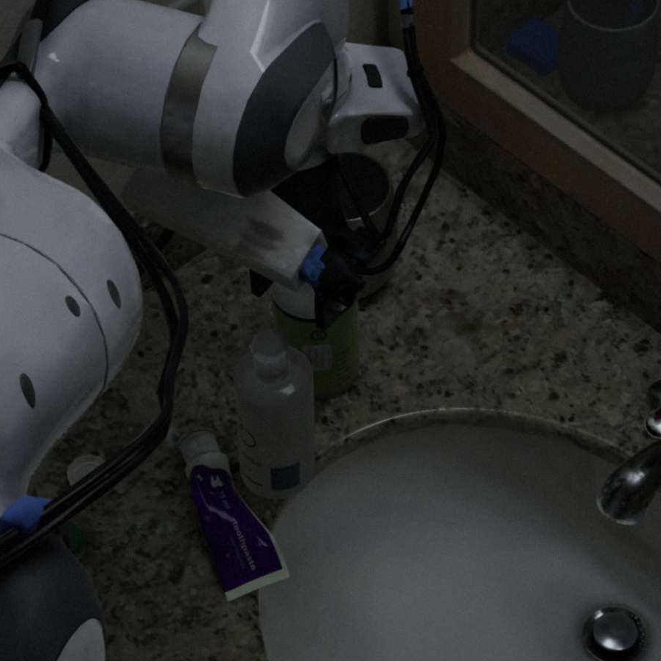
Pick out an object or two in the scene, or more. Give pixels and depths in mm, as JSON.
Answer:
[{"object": "purple tube", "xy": [244, 550], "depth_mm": 1531}, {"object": "faucet", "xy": [659, 422], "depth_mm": 1463}, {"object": "drain stopper", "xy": [618, 626], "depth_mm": 1660}]

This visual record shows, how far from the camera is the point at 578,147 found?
1611 mm

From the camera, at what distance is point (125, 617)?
4.976ft

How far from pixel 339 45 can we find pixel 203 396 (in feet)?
1.584

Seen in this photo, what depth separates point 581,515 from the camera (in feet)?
5.586

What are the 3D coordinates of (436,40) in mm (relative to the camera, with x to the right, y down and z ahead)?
(87, -237, 1680)

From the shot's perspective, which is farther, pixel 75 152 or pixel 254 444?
pixel 254 444

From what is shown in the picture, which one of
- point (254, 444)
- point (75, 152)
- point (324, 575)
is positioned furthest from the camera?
point (324, 575)

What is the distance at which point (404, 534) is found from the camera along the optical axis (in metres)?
1.683

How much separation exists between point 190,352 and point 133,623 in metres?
0.255

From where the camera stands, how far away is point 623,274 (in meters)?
1.660

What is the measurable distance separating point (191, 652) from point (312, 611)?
150mm

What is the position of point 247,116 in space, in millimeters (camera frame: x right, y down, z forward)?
(-46, -118, 1135)

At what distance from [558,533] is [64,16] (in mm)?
733

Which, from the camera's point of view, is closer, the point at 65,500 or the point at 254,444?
the point at 65,500

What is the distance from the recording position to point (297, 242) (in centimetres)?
124.7

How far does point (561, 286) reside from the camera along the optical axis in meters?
1.703

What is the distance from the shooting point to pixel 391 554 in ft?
5.495
